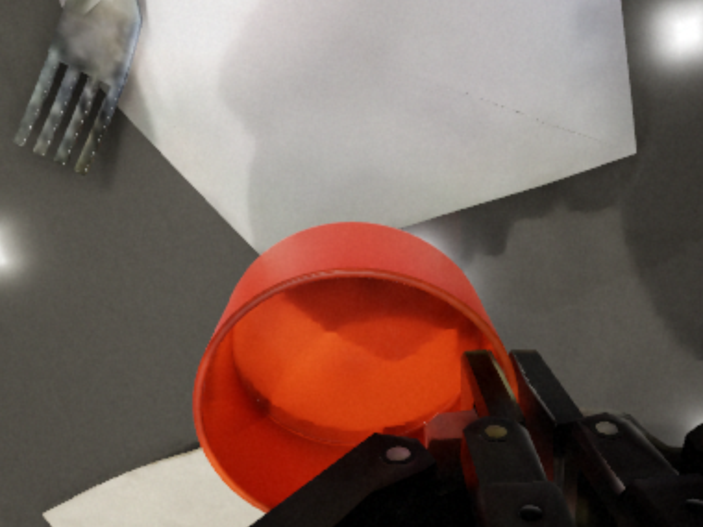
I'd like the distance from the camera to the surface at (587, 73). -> 20.9 cm
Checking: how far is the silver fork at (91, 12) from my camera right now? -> 20.9 cm
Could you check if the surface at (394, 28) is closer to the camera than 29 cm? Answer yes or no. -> yes
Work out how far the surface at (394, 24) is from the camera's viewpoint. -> 20.8 cm
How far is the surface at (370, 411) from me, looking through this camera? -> 19.8 cm
